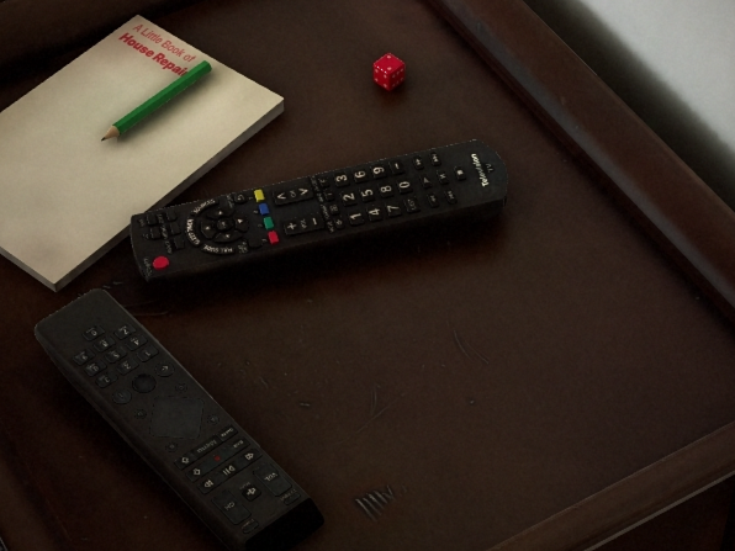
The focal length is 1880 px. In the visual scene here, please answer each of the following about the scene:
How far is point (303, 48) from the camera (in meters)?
1.157

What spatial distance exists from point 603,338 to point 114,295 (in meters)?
0.266

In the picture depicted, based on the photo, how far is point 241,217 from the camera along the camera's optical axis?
1.026m

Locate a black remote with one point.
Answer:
(263, 242)

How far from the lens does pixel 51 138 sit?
3.590 ft

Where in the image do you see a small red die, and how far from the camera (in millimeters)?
[390, 73], 1119 millimeters

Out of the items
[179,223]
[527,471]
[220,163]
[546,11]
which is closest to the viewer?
[527,471]

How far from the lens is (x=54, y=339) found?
970 millimetres

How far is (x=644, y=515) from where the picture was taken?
89.5 centimetres

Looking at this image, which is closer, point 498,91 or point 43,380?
point 43,380

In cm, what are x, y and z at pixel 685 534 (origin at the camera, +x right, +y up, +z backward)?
(17.3, -14.1, -102.2)

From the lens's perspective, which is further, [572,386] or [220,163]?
[220,163]

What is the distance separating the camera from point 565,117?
3.579ft

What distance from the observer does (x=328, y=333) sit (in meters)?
1.005

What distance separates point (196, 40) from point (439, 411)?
324mm

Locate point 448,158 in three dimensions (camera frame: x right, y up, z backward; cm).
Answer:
(4.5, 6.6, -105.4)

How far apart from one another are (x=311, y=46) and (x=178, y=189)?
0.147m

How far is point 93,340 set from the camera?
3.185 ft

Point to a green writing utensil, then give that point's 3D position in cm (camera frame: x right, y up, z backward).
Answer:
(188, 77), at (-10.6, 11.8, -111.7)

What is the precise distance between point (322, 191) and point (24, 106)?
7.86 inches
